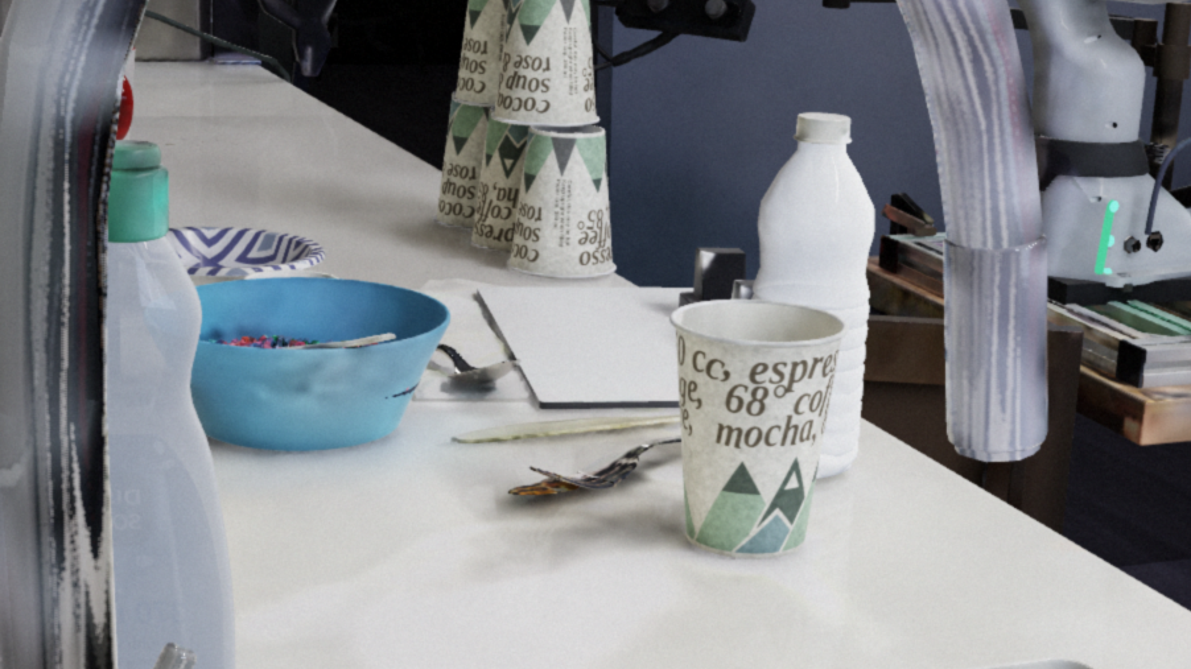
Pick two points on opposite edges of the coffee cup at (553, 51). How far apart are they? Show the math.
Actual size ≈ 7.2 cm
Edge pixels: (503, 51), (592, 51)
Size in the image = 592 - 503 = 89 px
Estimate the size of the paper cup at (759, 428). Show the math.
Actual size ≈ 13.5 cm
Edge pixels: (759, 299), (759, 557)
Size in the image = 557 - 299 = 258 px
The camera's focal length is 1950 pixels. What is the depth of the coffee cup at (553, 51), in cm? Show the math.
Distance from the camera = focal length * actual size / size in the image = 1950 * 7.2 / 89 = 157.8 cm
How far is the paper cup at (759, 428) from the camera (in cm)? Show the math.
Distance from the camera = focal length * actual size / size in the image = 1950 * 13.5 / 258 = 102.0 cm
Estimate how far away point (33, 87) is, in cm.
35.6
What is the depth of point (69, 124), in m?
0.359
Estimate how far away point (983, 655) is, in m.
0.867
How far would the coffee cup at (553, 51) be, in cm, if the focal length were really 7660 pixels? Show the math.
Distance from the camera = focal length * actual size / size in the image = 7660 * 7.2 / 89 = 619.7 cm
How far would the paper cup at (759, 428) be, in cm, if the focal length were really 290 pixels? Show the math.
Distance from the camera = focal length * actual size / size in the image = 290 * 13.5 / 258 = 15.2 cm
